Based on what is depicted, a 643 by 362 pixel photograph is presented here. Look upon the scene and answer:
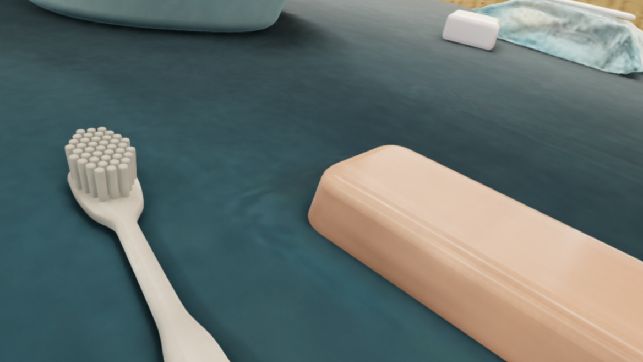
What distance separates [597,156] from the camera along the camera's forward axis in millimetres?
210

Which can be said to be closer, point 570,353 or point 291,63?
point 570,353

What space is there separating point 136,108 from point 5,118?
0.041 meters

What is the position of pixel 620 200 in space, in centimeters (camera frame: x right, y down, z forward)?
(12.1, 0.8, 17.0)

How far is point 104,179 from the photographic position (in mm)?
104

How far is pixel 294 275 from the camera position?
0.336 feet

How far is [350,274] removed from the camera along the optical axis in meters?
0.106

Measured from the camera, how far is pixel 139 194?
11.3 centimetres

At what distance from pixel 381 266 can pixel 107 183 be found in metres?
0.072

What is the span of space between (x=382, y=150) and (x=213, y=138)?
0.064 meters

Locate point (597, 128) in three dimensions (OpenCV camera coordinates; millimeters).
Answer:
(165, -31, 253)

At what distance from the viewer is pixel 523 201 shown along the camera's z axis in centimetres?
15.5

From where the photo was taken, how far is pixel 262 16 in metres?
0.305

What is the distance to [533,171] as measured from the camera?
0.593 feet

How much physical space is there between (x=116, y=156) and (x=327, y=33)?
0.285 metres

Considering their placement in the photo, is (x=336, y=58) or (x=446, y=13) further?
(x=446, y=13)

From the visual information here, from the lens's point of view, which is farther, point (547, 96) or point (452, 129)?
point (547, 96)

